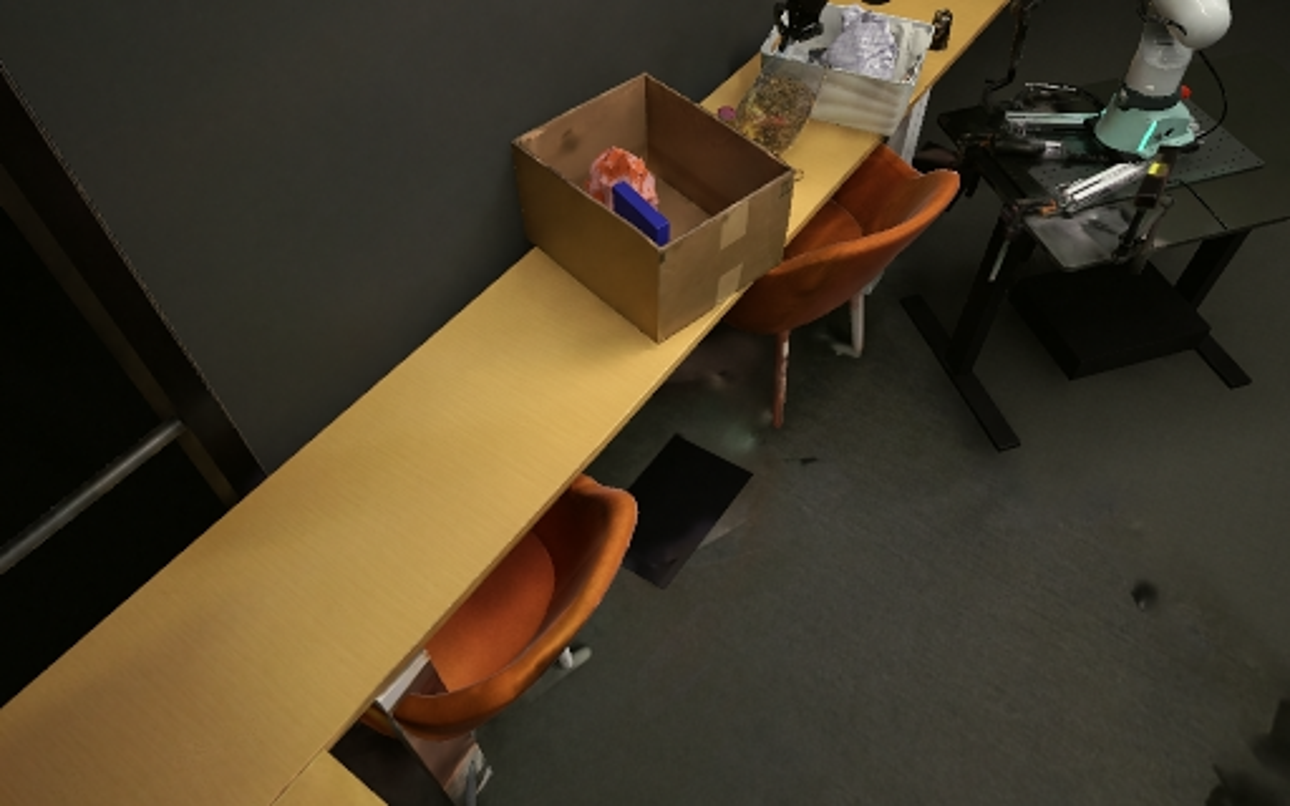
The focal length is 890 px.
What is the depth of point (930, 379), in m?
2.729
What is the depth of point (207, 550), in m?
1.564
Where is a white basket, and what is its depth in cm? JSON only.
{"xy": [865, 94], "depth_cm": 218.9}
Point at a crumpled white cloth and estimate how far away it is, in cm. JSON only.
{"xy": [915, 44], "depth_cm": 220.3}
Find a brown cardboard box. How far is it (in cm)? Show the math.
Pixel: (709, 245)
Opposite edges: (552, 118), (753, 279)
Size in pixels = √((753 − 552)² + (279 − 118)²) = 258 px
Actual size ≈ 54.9 cm
Depth = focal length × actual size ÷ size in pixels = 890 × 54.9 ÷ 258 = 189.4 cm
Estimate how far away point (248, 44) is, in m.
1.267
